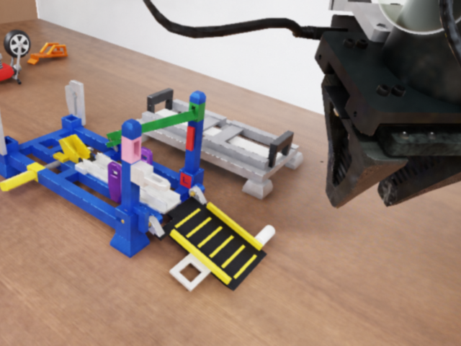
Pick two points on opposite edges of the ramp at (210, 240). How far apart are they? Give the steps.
Real size: about 10.0 cm
Endpoints: (174, 207), (248, 274)
Apparent size = sqrt((248 - 174)^2 + (274 - 207)^2) = 100 px
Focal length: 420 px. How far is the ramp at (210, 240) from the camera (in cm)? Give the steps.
Depth = focal length * real size / apparent size = 420 * 10.0 / 100 = 42.0 cm
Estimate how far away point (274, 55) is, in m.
0.776
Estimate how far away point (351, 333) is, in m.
0.356
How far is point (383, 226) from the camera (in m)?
0.490
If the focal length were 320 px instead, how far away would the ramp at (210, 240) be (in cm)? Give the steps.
Depth = focal length * real size / apparent size = 320 * 10.0 / 100 = 32.0 cm
